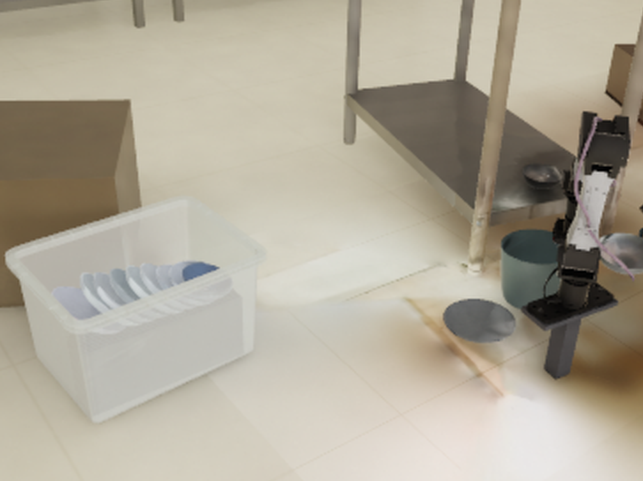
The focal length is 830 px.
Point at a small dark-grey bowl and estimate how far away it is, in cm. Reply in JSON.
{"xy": [532, 174], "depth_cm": 234.0}
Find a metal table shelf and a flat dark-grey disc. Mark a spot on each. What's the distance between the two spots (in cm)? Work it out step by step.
Metal table shelf: pixel (429, 129), depth ≈ 259.3 cm
Flat dark-grey disc: pixel (482, 320), depth ≈ 206.4 cm
Offset across the image ≈ 54.6 cm
Depth offset = 259.3 - 206.4 = 52.9 cm
Straight-line distance = sqrt(offset across the image^2 + depth offset^2) = sqrt(54.6^2 + 52.9^2) = 76.0 cm
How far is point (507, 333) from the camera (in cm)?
201.6
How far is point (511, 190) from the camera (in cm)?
227.5
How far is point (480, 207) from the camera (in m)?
2.130
